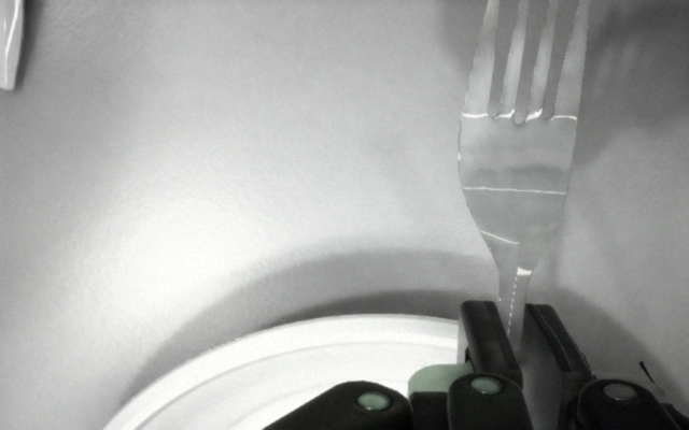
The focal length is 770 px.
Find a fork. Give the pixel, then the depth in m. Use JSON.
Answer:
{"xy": [522, 215], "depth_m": 0.159}

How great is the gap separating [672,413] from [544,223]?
4.6 centimetres

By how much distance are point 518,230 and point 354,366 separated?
99 mm

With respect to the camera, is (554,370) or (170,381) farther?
(170,381)

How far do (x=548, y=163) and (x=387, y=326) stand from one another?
0.08m

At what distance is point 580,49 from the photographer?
0.15 meters

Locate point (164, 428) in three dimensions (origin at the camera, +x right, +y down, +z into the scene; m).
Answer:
(-0.057, 0.067, 0.243)

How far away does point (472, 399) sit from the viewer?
0.12 meters

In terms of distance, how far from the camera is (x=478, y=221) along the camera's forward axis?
0.16 metres

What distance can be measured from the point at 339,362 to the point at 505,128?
0.11 m

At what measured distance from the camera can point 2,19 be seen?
22.8 cm

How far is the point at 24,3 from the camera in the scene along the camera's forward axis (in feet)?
0.75

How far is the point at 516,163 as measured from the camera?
0.531 ft

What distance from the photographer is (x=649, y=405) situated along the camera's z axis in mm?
118

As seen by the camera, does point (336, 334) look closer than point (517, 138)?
No

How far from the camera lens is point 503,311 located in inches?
6.29

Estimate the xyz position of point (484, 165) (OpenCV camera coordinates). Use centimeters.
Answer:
(3.0, -1.1, 16.2)
